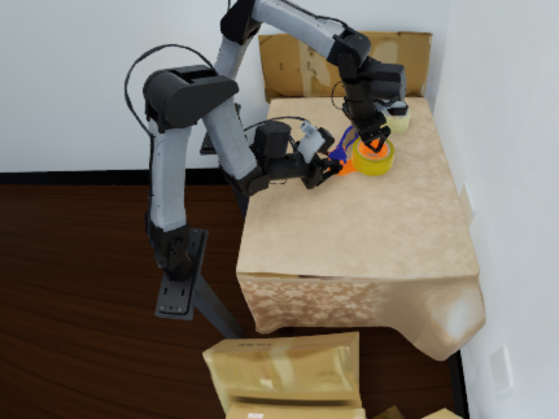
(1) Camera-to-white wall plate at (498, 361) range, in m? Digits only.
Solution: 0.577
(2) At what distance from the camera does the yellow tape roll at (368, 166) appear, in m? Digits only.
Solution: 0.812
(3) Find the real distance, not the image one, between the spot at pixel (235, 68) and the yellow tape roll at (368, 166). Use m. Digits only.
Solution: 0.396
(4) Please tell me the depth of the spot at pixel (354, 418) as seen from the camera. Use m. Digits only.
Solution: 0.695
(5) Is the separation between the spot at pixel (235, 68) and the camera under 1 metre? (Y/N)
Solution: Y.
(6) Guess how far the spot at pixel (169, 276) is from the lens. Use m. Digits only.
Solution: 0.704
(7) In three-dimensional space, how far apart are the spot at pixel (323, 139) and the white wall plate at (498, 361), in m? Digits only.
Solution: 0.590
